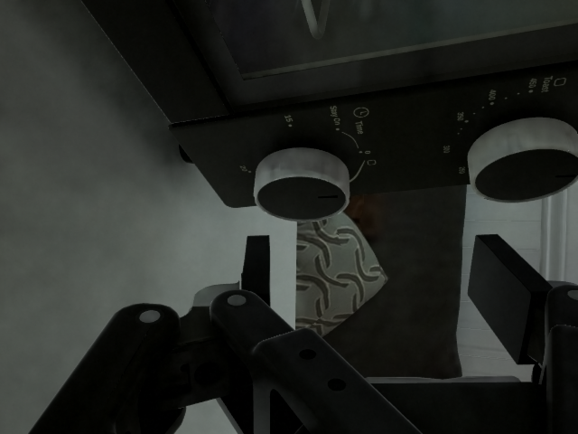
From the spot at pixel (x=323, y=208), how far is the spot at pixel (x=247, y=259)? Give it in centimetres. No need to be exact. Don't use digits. nine centimetres
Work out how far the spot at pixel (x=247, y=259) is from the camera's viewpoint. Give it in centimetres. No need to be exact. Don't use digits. fourteen centimetres
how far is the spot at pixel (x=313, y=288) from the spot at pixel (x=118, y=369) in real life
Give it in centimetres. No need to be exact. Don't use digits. one hundred seventeen centimetres
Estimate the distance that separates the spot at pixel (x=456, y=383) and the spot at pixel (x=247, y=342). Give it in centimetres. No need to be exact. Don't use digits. four centimetres
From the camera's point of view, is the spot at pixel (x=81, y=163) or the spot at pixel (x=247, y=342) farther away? the spot at pixel (x=81, y=163)
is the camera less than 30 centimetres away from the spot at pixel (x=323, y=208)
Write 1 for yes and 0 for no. 1
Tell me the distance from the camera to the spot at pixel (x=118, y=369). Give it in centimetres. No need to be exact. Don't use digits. nine centimetres
